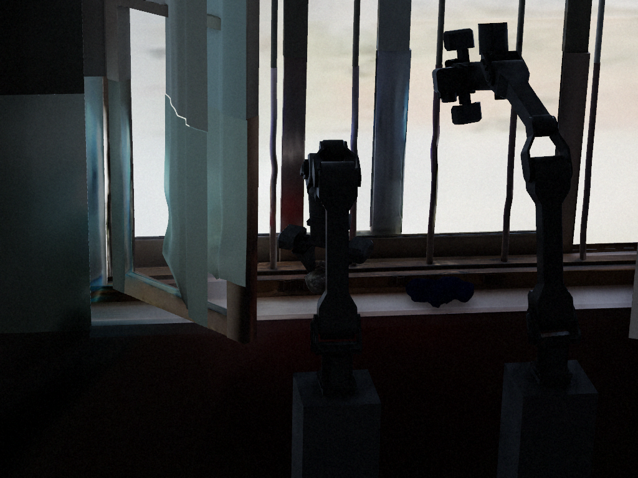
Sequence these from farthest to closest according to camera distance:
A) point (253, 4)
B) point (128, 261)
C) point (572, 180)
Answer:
point (572, 180) > point (128, 261) > point (253, 4)

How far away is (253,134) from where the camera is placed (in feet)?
9.98

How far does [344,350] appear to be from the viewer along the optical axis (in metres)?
3.07

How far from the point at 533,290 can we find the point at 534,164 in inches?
9.28

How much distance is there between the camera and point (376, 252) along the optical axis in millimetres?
3607

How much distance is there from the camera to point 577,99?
3.54m

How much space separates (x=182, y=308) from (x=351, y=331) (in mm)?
387

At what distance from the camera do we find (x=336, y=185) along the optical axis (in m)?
3.03

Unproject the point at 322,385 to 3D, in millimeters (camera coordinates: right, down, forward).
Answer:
(6, 263, 3080)

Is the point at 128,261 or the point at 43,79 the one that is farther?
the point at 128,261

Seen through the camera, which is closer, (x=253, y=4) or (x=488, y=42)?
(x=253, y=4)

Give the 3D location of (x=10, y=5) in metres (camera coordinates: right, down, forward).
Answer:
(-0.553, -0.420, 3.086)

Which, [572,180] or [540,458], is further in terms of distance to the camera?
[572,180]

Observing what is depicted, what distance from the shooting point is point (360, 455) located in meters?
3.09

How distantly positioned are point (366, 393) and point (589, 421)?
413 mm

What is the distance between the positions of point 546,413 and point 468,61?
0.74m

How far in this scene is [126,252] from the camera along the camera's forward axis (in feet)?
11.06

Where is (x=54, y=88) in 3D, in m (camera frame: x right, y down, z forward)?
(-0.485, -0.276, 3.153)

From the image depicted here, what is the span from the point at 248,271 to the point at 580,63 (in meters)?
0.87

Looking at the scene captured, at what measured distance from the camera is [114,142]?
129.92 inches

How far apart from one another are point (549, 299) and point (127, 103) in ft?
2.88

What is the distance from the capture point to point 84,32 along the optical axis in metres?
3.24

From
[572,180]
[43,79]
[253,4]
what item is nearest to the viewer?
[253,4]
